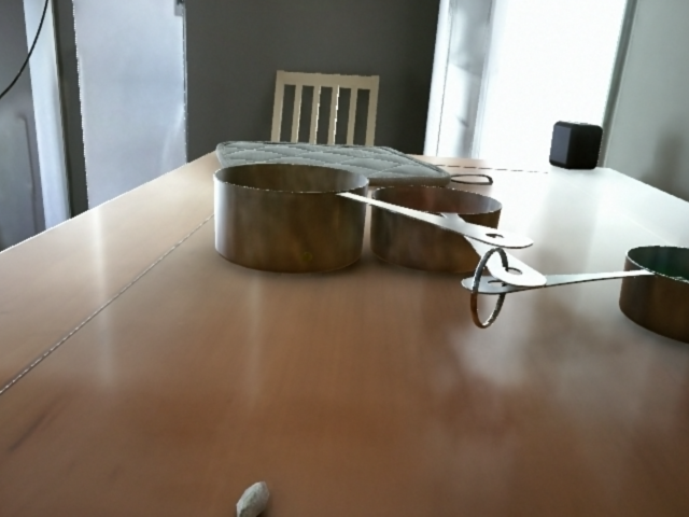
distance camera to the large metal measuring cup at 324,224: 28.4 cm
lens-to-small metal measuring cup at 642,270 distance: 24.6 cm
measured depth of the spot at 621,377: 21.2 cm
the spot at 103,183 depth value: 212.4 cm
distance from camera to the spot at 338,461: 15.5 cm
